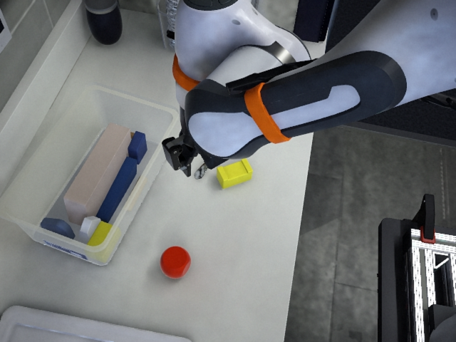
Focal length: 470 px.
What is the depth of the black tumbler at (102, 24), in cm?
113.1
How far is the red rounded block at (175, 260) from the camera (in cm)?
79.8
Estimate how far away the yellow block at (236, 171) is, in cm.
95.3
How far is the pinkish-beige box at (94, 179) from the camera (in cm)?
89.7
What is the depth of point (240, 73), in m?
0.51
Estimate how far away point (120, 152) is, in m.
0.91
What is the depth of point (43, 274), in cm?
84.1
